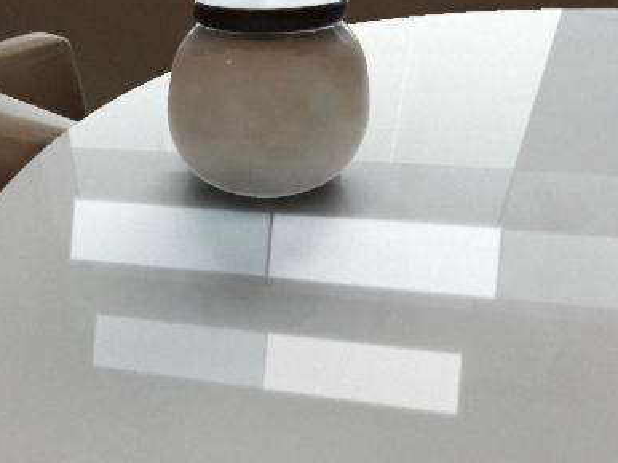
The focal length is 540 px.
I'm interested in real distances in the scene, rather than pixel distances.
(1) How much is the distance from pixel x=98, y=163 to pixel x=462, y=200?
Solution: 12.9 cm
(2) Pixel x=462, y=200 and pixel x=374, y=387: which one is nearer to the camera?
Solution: Pixel x=374, y=387 is nearer.
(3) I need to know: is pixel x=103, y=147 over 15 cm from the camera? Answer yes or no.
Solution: yes
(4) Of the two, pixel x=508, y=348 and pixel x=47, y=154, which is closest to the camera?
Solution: Pretty sure it's pixel x=508, y=348.
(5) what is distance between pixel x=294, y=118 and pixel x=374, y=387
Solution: Approximately 7.7 cm.
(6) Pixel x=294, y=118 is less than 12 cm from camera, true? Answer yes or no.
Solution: no
